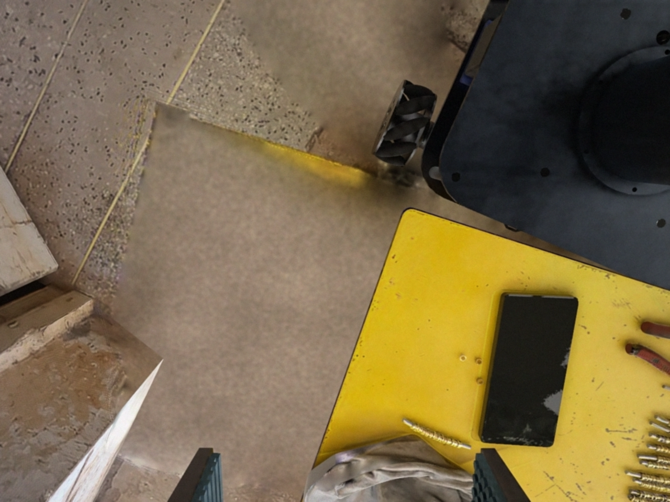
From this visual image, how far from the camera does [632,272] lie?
65.5cm

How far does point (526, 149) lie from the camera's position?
61.7 cm

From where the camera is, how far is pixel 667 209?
635mm

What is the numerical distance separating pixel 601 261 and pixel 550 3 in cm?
36.0

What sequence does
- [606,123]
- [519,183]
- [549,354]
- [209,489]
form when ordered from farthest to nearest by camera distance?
[519,183]
[606,123]
[549,354]
[209,489]

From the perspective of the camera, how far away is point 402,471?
15.97 inches

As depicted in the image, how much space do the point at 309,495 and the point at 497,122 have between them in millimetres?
509

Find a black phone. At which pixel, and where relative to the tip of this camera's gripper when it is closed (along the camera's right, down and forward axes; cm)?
[531, 346], offset (17.3, 1.0, 23.6)

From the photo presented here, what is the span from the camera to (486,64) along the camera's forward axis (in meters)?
0.593

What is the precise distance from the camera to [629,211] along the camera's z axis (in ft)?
2.085

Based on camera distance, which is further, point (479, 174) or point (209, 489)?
point (479, 174)

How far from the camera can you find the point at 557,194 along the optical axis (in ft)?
2.068

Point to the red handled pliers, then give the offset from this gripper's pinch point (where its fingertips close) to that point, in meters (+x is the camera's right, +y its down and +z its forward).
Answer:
(631,348), offset (0.263, 0.012, 0.236)

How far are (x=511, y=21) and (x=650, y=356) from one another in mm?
435

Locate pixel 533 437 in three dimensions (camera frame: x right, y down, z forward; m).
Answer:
(0.188, 0.177, 0.424)

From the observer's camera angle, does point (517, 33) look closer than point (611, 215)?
Yes

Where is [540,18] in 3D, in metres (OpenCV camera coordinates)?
(0.266, -0.302, 0.580)

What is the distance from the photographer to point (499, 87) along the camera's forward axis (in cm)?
59.9

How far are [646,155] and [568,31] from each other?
0.200m
